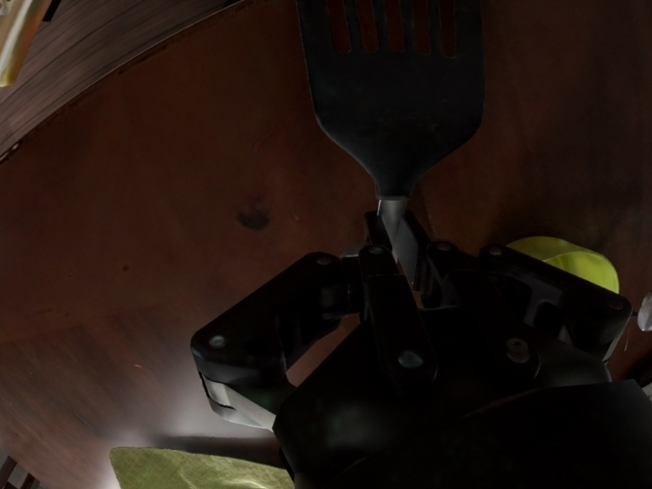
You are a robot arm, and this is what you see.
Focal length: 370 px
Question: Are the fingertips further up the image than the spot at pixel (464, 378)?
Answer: Yes.

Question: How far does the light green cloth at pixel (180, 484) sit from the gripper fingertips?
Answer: About 35.8 centimeters.

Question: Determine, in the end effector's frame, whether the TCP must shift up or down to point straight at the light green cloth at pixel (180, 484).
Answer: Down.

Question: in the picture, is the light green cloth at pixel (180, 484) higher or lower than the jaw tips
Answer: Lower.

